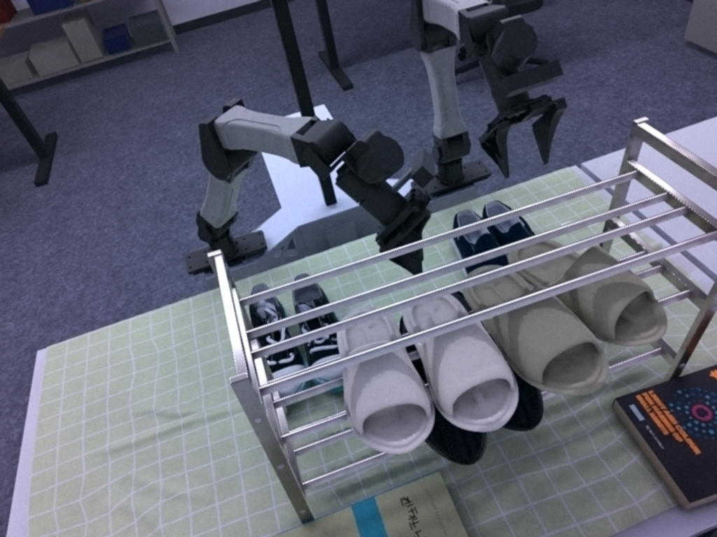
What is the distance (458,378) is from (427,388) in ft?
0.225

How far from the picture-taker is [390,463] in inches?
34.59

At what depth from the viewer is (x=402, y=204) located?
32.76 inches

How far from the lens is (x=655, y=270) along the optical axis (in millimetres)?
804

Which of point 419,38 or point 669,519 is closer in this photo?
point 669,519

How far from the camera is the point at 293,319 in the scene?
697mm

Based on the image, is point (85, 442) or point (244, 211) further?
point (244, 211)

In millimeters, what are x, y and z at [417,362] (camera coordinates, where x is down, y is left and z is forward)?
(143, -90, 809)

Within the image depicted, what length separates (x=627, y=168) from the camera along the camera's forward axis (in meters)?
0.811

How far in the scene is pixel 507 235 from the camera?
3.648 ft

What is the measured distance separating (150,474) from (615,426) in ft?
2.600

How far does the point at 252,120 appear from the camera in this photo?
87.5 centimetres

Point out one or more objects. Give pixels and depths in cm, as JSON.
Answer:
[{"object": "metal shoe rack", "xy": [251, 391], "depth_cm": 57.1}, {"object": "white slipper", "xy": [469, 367], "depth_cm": 67.4}]

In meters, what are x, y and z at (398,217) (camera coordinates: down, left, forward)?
(-0.078, -0.061, 0.821)

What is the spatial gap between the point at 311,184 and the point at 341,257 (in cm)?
32.3

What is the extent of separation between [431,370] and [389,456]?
199 mm

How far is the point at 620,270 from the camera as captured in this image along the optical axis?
67.1 cm

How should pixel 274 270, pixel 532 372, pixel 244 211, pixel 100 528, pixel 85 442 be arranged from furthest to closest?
pixel 244 211
pixel 274 270
pixel 85 442
pixel 100 528
pixel 532 372
